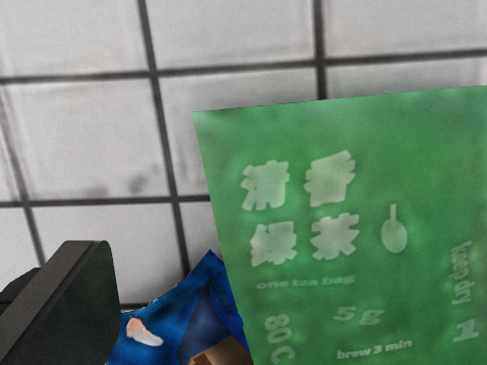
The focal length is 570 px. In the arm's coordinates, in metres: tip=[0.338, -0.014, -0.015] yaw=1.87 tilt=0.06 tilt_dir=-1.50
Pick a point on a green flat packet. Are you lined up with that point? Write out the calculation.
Green flat packet: pixel (410, 195)
Spot straight below the gripper: (338, 192)
Gap right in the picture ≈ 0.021 m
Gap up in the picture ≈ -0.001 m
Picture right, in the arm's axes = (cos(yaw), sin(yaw)) = (cos(1.87), sin(1.87)) = (-0.295, 0.956)
Picture up, in the arm's axes = (-sin(yaw), cos(yaw)) = (-0.956, -0.295)
Move = gap right × picture right + gap up × picture up = 0.021 × (-0.295, 0.956) + (-0.001) × (-0.956, -0.295) = (-0.005, 0.020) m
Goal = tip + move = (0.338, -0.014) + (-0.005, 0.020) = (0.333, 0.006) m
Length of the move = √((-0.005)² + 0.020²) = 0.021 m
Lined up (within 0.02 m)? 0.021 ≥ 0.02, so no
